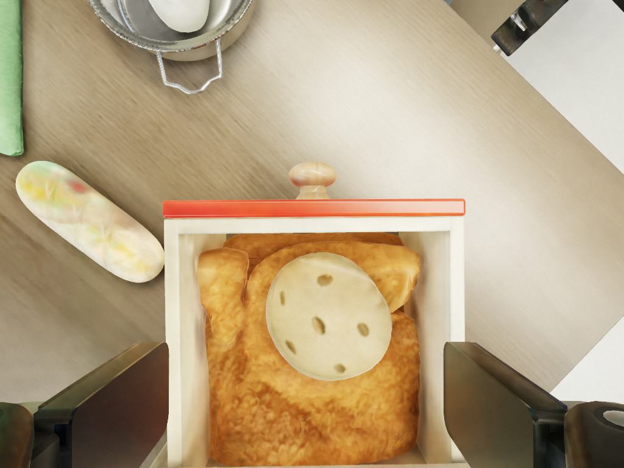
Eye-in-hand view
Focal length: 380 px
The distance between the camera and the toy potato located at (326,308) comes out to 14.5 cm.
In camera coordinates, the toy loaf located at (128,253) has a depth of 21.8 cm.
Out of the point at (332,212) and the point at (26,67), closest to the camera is the point at (332,212).
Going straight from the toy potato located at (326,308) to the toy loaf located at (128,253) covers 13.3 cm.
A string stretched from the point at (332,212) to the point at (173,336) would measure 7.6 cm.
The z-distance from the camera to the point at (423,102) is 24.0 cm.
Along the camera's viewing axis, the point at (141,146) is 24.0 cm out.
